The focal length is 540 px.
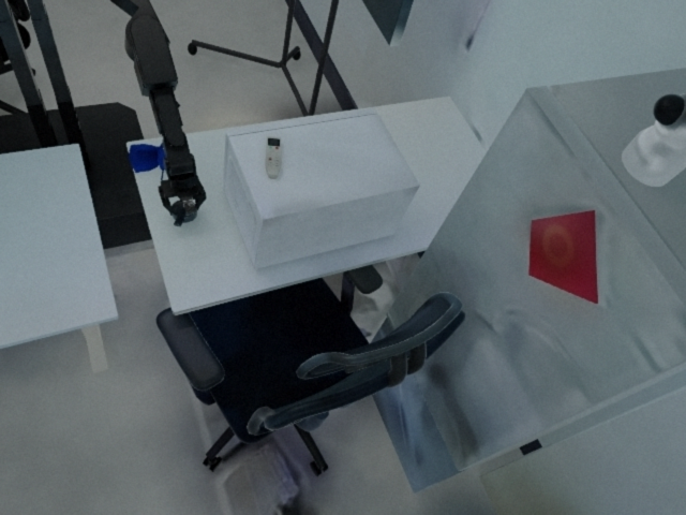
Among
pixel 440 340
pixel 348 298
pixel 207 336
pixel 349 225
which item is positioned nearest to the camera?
pixel 440 340

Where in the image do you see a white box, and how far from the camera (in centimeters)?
(370, 180), 143.6 centimeters

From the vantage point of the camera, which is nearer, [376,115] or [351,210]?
[351,210]

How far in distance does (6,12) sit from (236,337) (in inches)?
45.30

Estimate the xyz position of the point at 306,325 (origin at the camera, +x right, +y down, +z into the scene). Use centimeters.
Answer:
(-11.8, 21.7, 172.4)

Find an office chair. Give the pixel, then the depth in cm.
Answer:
(291, 351), 166.8 cm

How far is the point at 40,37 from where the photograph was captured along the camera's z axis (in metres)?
1.65

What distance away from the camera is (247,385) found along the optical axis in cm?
158.7

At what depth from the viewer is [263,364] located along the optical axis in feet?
5.35

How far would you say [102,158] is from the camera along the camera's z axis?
2.21 metres

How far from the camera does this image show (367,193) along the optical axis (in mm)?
1411

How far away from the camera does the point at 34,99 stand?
1824 millimetres

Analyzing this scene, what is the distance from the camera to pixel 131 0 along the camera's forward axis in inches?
52.14

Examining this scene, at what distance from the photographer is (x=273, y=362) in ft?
5.38

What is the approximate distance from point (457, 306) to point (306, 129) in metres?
0.70

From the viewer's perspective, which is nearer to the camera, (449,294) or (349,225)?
(449,294)

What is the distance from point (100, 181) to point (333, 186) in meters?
1.21

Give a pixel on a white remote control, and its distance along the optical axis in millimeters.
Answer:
(274, 166), 1371 millimeters

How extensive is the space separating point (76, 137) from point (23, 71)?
0.34m

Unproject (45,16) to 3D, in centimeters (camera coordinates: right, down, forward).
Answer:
(-88.5, -71.6, 160.8)
